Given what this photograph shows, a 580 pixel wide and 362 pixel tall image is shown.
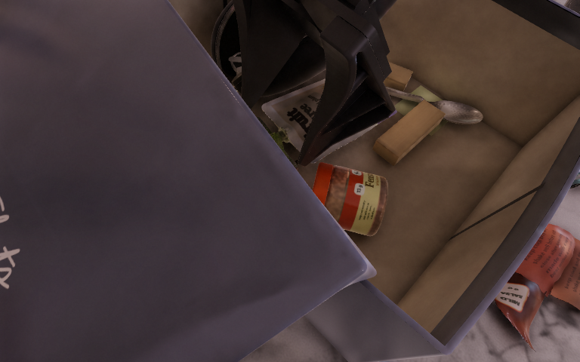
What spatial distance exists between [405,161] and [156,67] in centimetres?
22.6

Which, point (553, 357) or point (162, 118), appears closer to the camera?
point (162, 118)

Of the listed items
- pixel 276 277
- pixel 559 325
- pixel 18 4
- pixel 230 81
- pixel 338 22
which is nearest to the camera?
pixel 276 277

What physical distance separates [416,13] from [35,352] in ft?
1.248

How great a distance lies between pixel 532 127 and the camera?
11.78 inches

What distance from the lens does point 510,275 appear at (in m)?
0.126

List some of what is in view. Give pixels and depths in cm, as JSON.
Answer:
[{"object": "wooden block", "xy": [405, 139], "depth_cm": 28.9}, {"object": "small jar", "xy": [350, 206], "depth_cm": 22.1}]

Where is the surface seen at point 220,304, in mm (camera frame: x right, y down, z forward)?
(-22, 39, 103)

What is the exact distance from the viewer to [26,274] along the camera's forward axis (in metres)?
0.134

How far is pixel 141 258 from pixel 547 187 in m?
0.196

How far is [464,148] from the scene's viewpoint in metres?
0.310

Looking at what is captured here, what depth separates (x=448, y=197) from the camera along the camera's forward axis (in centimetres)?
27.8

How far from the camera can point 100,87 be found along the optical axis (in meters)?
0.156

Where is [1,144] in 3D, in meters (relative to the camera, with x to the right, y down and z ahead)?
(-0.149, -0.019, 0.167)

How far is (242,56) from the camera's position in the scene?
0.817 feet

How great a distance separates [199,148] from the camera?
0.126 meters

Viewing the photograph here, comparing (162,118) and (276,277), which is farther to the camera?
(162,118)

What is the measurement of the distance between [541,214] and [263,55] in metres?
0.208
